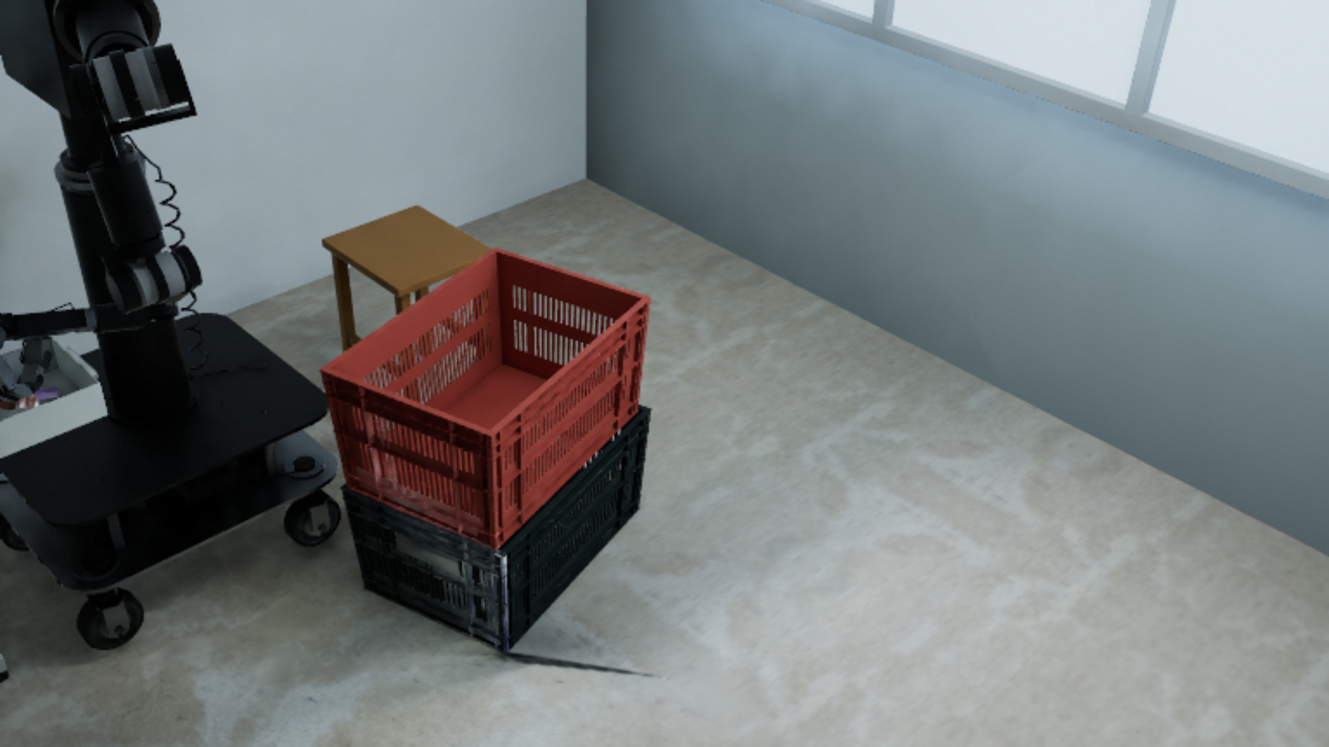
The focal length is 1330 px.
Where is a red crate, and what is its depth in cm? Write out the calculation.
Location: (487, 426)
Endpoints: (370, 497), (594, 278)
Span in pixels = sqrt((594 - 370)^2 + (497 - 278)^2) = 313 px
True span ≈ 68.4 cm
Depth = focal length * true span / span in pixels = 1330 * 68.4 / 313 = 290.6 cm
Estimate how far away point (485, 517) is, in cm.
264.1
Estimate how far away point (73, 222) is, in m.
2.57
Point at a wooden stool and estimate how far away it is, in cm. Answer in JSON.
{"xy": [409, 255], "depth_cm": 333.7}
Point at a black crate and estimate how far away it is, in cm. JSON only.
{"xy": [443, 559], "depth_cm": 278.6}
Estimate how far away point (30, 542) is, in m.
2.76
